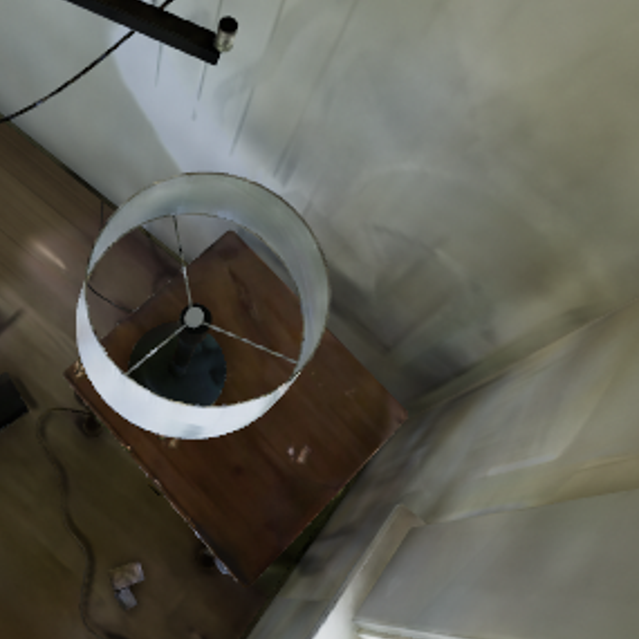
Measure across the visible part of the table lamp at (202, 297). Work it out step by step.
Physical size: about 30.7 cm
Edges: (115, 410), (280, 197)
Apparent size = sqrt((280 - 115)^2 + (410 - 197)^2) = 269 px
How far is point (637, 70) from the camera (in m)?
0.771
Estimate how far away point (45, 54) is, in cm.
161.2
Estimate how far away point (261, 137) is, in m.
1.306
